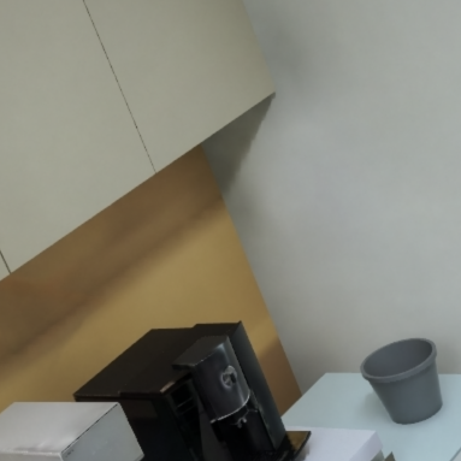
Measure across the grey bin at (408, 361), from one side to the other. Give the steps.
Physical size ≈ 15.5 cm
Edge pixels: (375, 392), (438, 371)
Apparent size = sqrt((438 - 375)^2 + (392 - 371)^2) = 66 px
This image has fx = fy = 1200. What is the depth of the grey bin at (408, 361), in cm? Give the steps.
Depth = focal length * physical size / apparent size = 1200 * 15.5 / 66 = 281.8 cm
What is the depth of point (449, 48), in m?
2.562
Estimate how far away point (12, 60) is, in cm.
238.0
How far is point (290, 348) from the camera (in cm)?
337.3
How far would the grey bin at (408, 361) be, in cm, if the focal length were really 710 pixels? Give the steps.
Depth = focal length * physical size / apparent size = 710 * 15.5 / 66 = 166.7 cm
